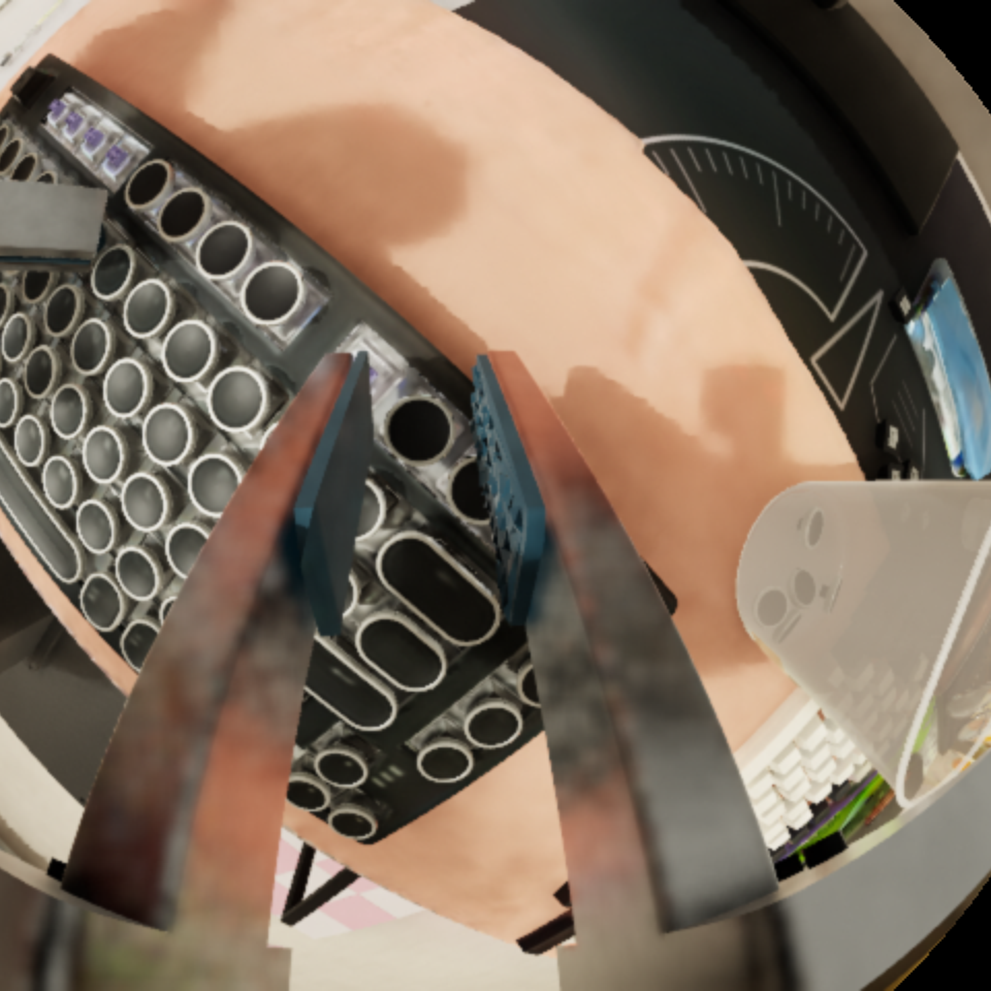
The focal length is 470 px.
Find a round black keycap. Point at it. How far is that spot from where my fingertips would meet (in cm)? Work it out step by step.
Where the fingertips would meet: at (421, 395), depth ≈ 9.4 cm
Round black keycap: at (407, 428), depth ≈ 10.4 cm
Forward = object depth − fingertip depth = 10.4 − 9.4 = 1.0 cm
Right of the fingertips ≈ -0.3 cm
Down from the fingertips ≈ 0.5 cm
Distance = √(forward² + right² + down²) = √(1.0² + (-0.3)² + 0.5²) = 1.2 cm
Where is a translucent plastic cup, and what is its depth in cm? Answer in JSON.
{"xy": [907, 620], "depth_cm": 6.2}
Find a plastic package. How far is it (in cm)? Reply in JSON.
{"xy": [936, 370], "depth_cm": 12.7}
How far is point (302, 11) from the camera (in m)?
0.112
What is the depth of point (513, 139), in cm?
12.5
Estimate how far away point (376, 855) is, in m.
0.163
